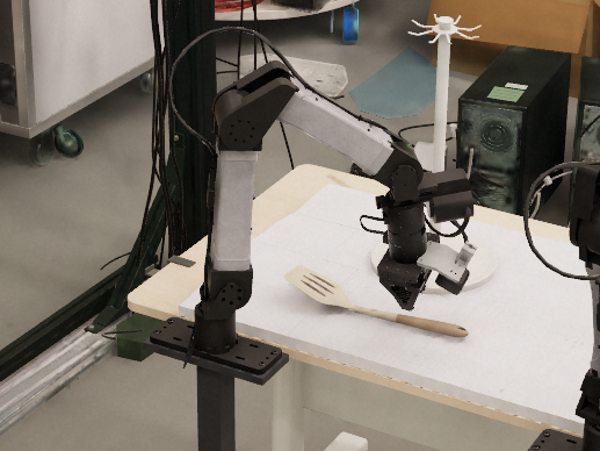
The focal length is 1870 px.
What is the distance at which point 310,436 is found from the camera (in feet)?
12.386

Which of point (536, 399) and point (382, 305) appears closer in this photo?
point (536, 399)

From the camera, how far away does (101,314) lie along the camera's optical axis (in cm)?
410.0

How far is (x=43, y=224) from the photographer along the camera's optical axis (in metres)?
4.576

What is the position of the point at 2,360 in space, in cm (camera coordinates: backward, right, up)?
(-394.4, -62.7, -28.5)

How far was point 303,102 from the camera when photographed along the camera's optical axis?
2.623m

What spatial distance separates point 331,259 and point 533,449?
2.070 ft

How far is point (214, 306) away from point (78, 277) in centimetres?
165.5

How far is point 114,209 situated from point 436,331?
191.5 centimetres

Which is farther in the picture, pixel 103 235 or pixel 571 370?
pixel 103 235

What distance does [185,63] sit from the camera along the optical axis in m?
4.104

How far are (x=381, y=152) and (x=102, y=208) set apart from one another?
207.3cm

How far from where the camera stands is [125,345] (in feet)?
13.176

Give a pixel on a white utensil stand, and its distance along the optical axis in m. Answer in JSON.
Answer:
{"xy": [445, 21], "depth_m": 2.865}

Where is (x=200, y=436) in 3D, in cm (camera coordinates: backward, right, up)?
(-288.1, -15.4, -32.5)

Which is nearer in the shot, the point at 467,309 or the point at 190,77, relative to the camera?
the point at 467,309

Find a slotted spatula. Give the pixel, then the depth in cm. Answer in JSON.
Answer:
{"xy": [325, 295], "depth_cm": 292.9}

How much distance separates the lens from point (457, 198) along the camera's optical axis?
2.736 metres

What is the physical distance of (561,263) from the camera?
3.084m
